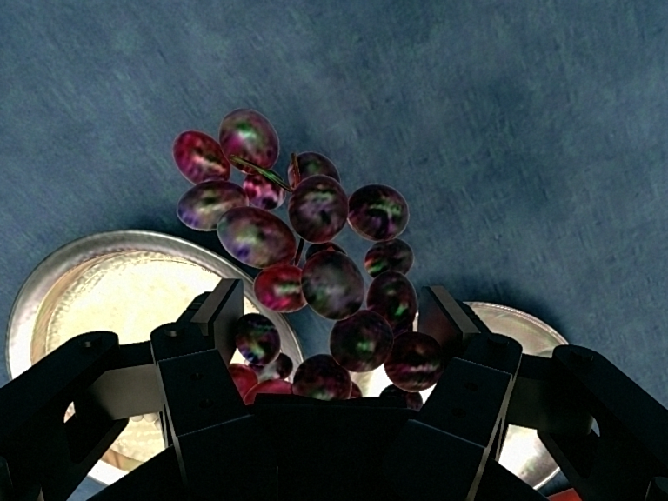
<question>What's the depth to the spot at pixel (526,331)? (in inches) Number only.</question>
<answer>8.8</answer>
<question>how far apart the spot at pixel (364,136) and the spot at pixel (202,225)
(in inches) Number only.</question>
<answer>4.0</answer>
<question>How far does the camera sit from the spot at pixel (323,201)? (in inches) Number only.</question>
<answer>4.4</answer>
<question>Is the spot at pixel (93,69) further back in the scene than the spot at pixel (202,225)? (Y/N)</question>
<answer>Y</answer>
